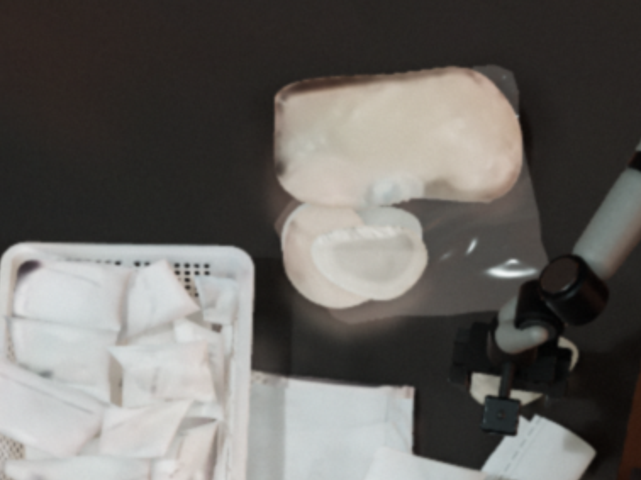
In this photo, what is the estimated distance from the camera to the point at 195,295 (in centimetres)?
483.2

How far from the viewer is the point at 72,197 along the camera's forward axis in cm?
491.6

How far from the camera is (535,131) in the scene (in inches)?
195.83

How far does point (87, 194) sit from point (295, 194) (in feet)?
0.88

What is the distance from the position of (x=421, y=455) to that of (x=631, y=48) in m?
0.68

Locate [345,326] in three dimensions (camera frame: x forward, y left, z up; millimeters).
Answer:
(4807, -30, -107)

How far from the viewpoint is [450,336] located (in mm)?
4799

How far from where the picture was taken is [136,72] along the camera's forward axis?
16.492ft

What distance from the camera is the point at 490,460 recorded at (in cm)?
467.5

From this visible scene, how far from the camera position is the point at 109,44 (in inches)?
198.87

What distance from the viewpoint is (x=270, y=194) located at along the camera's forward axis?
491.9cm

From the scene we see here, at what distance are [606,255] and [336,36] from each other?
85.0 centimetres

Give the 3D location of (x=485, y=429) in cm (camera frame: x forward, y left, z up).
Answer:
(440.1, -18.7, -21.5)

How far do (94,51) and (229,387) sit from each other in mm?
585

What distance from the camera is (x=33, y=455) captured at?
15.196ft

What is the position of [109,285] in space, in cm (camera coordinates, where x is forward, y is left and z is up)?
(467.9, 25.3, -5.5)
